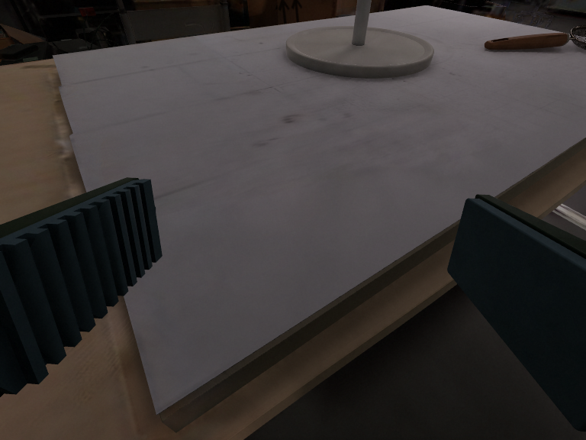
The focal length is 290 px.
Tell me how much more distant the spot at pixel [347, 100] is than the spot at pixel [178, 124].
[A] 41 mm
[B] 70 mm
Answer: A
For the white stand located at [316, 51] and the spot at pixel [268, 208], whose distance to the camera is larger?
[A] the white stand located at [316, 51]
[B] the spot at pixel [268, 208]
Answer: A
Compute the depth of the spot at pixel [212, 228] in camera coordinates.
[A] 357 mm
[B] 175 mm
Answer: B
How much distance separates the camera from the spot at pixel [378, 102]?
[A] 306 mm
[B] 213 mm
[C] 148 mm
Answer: A
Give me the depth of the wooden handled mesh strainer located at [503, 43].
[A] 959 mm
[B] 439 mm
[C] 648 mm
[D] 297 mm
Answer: B
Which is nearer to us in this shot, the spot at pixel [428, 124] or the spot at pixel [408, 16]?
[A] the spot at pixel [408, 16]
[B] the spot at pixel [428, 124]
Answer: B
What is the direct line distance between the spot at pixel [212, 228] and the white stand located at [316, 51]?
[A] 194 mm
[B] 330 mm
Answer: B
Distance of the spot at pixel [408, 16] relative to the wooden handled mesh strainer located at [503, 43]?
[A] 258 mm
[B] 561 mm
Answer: A
